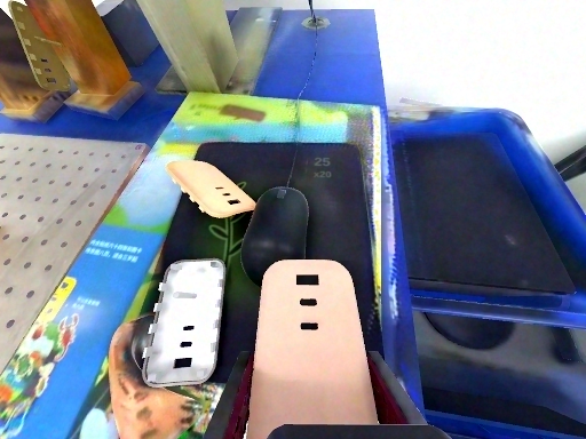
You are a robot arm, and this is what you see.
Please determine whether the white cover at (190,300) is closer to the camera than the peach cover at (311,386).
no
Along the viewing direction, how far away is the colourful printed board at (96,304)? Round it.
Depth: 16cm.
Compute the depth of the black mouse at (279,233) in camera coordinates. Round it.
It's about 14cm away.
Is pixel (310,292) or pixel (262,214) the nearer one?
Pixel (310,292) is closest.
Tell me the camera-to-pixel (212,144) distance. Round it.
23cm or so.
